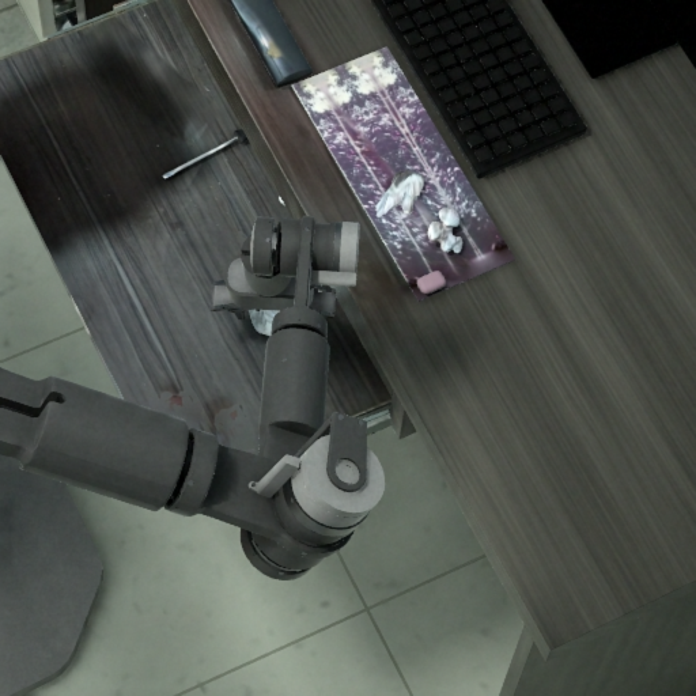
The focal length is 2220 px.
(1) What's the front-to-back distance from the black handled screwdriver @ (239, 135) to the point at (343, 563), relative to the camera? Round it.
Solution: Close to 0.6 metres.
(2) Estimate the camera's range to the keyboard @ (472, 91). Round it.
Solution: The depth is 2.5 metres.
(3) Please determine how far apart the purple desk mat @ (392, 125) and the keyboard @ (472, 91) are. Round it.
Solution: Around 0.1 metres.
